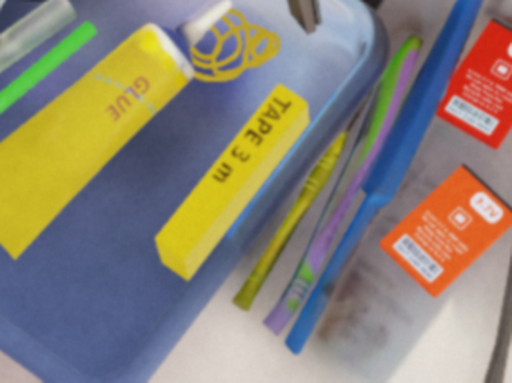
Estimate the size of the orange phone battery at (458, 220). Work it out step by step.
True size ≈ 5.2 cm
Edges: (405, 271), (491, 190)
Size in the image = √((491 − 405)² + (271 − 190)²) = 118 px
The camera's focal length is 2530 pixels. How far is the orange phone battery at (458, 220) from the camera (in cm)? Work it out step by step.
Distance = focal length × true size ÷ size in the image = 2530 × 5.2 ÷ 118 = 111.5 cm
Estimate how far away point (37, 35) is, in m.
1.13
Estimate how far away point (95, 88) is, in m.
1.10
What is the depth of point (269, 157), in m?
1.08
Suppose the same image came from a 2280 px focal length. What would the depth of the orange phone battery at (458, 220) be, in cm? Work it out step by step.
Distance = focal length × true size ÷ size in the image = 2280 × 5.2 ÷ 118 = 100.5 cm
